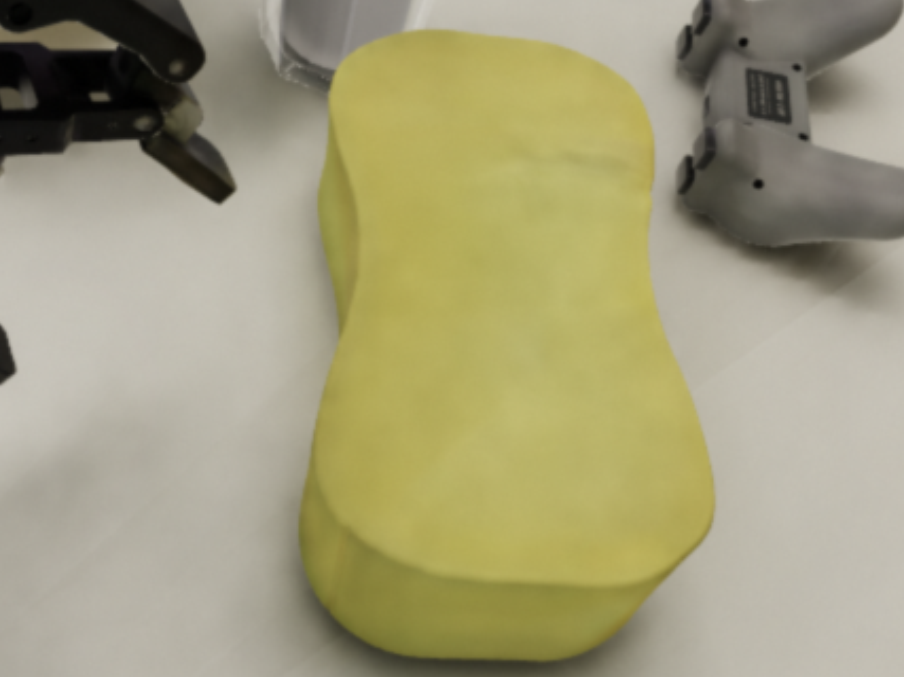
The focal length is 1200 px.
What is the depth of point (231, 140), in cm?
50.0
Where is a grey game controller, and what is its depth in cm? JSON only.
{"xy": [767, 142], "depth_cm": 49.5}
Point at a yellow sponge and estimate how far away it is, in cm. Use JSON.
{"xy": [502, 252], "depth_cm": 39.8}
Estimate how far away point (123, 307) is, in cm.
44.7
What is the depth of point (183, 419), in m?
0.425
